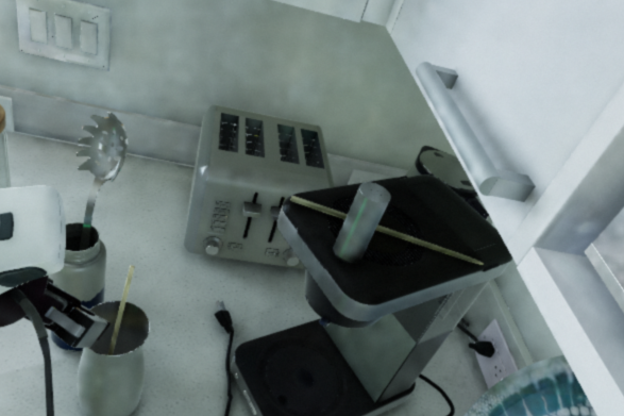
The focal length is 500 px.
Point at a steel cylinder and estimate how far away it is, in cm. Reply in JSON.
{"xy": [367, 202], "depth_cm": 47.1}
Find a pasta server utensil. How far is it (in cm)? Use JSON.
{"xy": [111, 120], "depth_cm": 64.1}
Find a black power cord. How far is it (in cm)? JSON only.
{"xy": [225, 316], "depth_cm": 82.9}
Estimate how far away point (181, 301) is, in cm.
85.9
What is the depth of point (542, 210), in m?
0.307
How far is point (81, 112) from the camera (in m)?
1.068
